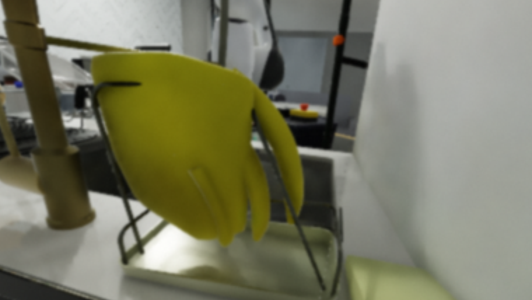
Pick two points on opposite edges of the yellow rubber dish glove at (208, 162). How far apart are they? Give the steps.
True size ≈ 16.3 cm
Endpoints: (177, 53), (231, 242)
Apparent size = sqrt((231 - 177)^2 + (242 - 53)^2) = 197 px
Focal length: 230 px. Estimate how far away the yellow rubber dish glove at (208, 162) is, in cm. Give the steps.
Distance from the camera = focal length * true size / apparent size = 230 * 16.3 / 197 = 19.0 cm
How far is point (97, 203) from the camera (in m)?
0.329
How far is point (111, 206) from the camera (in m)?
0.324
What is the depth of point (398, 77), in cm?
37.8
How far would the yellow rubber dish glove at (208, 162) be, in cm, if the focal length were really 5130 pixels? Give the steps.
Distance from the camera = focal length * true size / apparent size = 5130 * 16.3 / 197 = 424.5 cm
